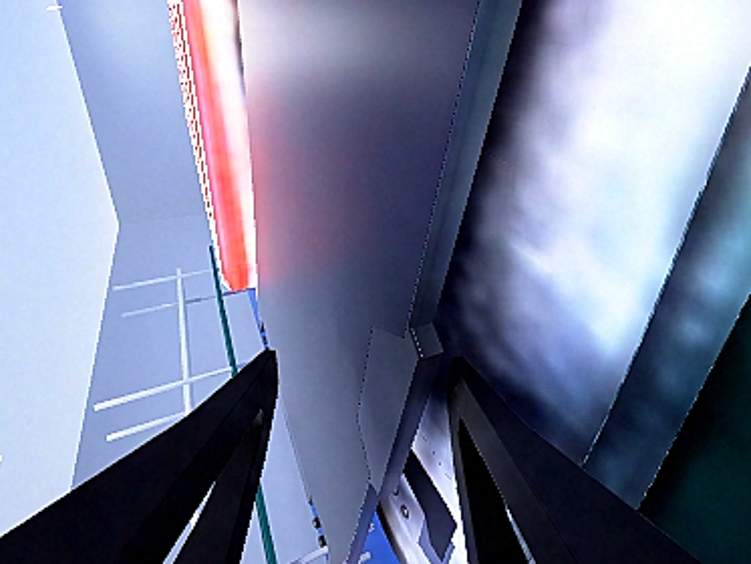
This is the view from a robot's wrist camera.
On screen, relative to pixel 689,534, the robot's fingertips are higher.
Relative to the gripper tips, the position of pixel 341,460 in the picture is lower.
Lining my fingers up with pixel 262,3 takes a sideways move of 4 cm left.
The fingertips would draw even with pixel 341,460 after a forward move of 2 cm.
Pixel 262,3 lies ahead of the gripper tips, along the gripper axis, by 9 cm.
